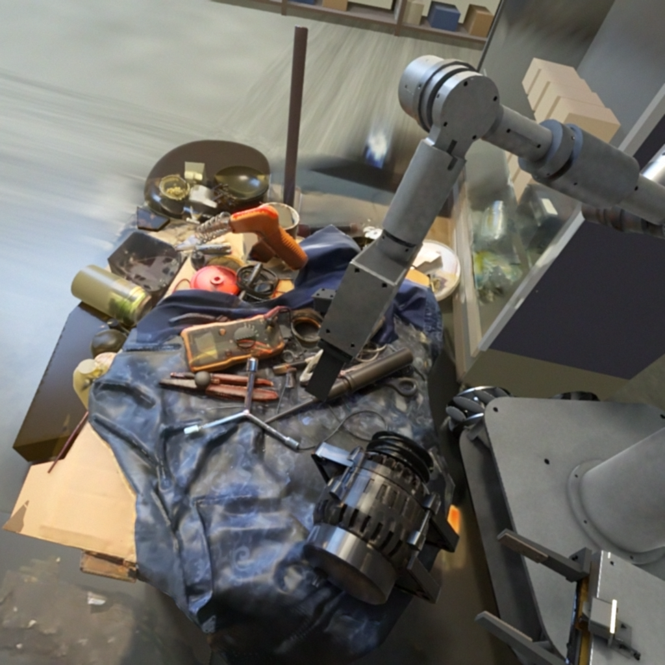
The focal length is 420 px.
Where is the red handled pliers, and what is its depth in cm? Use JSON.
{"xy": [223, 391], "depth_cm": 64.8}
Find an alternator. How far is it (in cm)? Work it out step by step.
Location: (369, 503)
Opposite edges: (313, 511), (449, 523)
Size in pixels = √((449 - 313)² + (523 - 511)²) = 137 px
Actual size ≈ 16.1 cm
Distance = focal length · actual size / size in pixels = 420 · 16.1 / 137 = 49.4 cm
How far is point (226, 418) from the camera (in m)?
0.623
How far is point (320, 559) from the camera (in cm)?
46.5
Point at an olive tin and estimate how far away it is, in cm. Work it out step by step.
Location: (106, 286)
Opposite edges: (103, 311), (120, 277)
Size in pixels = √((120 - 103)² + (311 - 277)²) = 38 px
Actual size ≈ 10.1 cm
Distance = focal length · actual size / size in pixels = 420 · 10.1 / 38 = 111.6 cm
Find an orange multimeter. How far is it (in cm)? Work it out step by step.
Location: (226, 351)
Opposite edges: (186, 353), (280, 330)
Size in pixels = √((280 - 186)² + (353 - 330)²) = 97 px
Actual size ≈ 15.3 cm
Distance = focal length · actual size / size in pixels = 420 · 15.3 / 97 = 66.2 cm
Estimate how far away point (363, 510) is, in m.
0.458
